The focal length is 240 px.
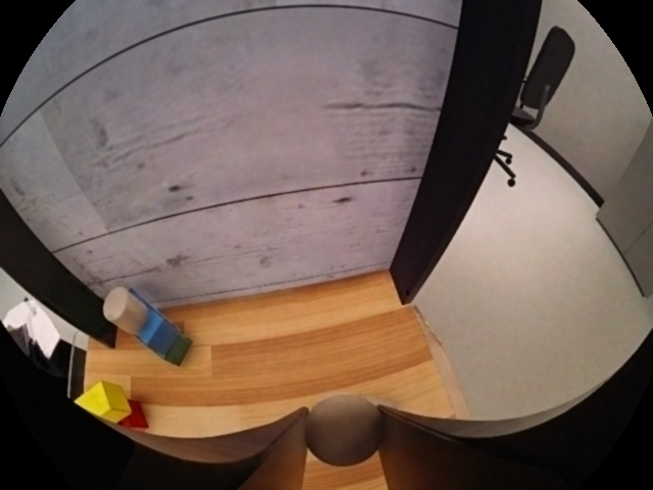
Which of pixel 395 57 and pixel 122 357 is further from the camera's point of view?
pixel 122 357

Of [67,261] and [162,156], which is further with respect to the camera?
[67,261]

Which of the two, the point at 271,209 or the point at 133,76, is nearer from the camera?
the point at 133,76

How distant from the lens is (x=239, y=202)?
145 millimetres

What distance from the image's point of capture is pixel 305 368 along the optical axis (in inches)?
7.57

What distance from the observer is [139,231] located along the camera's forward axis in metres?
0.137

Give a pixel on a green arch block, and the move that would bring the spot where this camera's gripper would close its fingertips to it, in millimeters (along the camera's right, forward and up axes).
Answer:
(179, 350), offset (-142, 95, -26)

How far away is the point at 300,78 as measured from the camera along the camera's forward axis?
9.4 cm

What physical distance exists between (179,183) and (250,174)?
4.4 cm

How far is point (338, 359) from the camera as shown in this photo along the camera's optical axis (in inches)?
7.77

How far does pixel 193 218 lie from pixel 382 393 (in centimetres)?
20.2

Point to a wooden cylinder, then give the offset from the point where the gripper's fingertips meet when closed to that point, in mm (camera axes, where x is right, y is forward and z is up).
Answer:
(350,435), offset (3, -19, 5)

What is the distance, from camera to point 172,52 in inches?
2.62

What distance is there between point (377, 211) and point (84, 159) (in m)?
0.206

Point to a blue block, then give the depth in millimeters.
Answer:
(157, 332), 150 millimeters

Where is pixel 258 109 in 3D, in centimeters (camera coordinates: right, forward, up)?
(-3.3, 10.2, 6.6)

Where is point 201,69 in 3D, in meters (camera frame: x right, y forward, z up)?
(-0.056, 0.078, 0.078)

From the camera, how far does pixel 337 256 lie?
0.708 feet

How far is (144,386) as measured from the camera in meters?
0.164

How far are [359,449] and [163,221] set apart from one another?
0.550 feet
